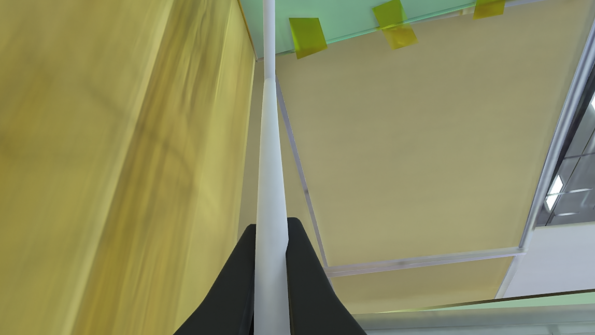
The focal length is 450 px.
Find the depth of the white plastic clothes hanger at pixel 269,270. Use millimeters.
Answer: Approximately 87 mm
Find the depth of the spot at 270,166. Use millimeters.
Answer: Approximately 123 mm
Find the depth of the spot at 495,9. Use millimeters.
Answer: Approximately 843 mm
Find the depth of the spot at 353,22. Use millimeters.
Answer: Approximately 828 mm
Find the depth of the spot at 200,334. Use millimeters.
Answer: Approximately 70 mm
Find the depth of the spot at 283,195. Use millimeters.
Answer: Approximately 109 mm
